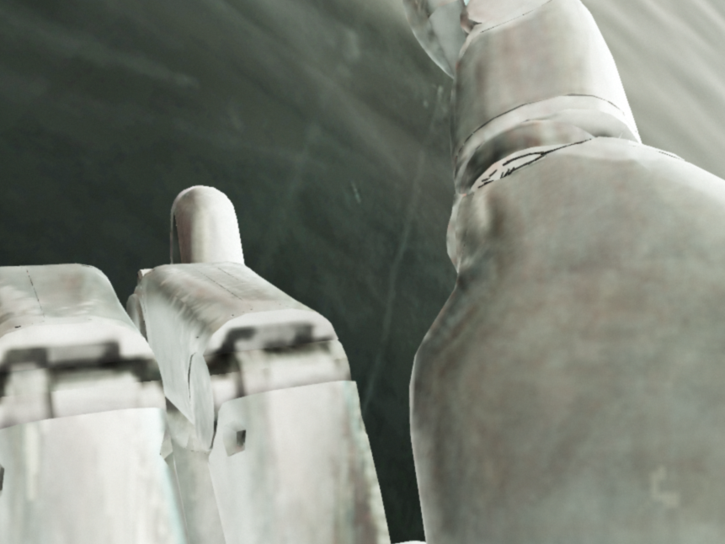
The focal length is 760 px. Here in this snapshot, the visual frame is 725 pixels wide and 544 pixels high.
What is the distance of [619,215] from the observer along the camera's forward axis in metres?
0.065

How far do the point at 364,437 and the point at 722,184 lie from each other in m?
0.040

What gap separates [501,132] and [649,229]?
29mm

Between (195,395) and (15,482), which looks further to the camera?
(195,395)

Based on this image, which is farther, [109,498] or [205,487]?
[205,487]

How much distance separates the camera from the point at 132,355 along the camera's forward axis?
6.8 cm

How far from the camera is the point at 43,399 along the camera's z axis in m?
0.062

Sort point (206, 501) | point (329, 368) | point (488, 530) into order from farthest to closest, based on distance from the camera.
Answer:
1. point (206, 501)
2. point (329, 368)
3. point (488, 530)

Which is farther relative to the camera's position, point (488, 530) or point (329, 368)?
point (329, 368)

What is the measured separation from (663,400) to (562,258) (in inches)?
0.65

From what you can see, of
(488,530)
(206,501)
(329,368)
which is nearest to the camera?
(488,530)

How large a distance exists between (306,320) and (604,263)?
0.032 meters

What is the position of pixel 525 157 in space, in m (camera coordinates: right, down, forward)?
(0.018, -0.012, 0.082)

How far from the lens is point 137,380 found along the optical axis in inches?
2.59

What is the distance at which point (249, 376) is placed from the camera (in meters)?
0.074

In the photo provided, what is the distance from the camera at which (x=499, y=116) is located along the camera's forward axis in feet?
0.294

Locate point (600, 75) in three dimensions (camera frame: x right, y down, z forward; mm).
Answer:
(28, -23, 89)

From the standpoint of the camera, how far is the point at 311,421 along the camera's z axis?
2.82 inches

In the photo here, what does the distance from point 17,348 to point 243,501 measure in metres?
0.023

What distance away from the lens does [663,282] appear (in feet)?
0.188

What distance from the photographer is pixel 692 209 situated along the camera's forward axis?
0.063 meters

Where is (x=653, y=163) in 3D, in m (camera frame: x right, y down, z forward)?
(0.027, -0.010, 0.071)
